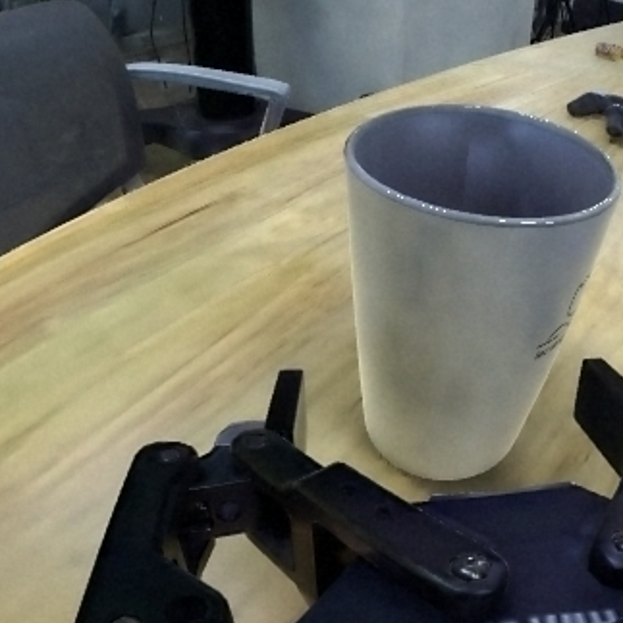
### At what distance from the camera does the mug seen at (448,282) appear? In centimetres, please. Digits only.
13.3

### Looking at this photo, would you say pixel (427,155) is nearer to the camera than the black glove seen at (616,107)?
Yes

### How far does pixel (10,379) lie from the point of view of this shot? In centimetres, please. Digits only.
25.9

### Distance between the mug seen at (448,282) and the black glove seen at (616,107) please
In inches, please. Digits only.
20.2

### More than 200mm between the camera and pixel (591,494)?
No

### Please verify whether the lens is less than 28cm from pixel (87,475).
Yes

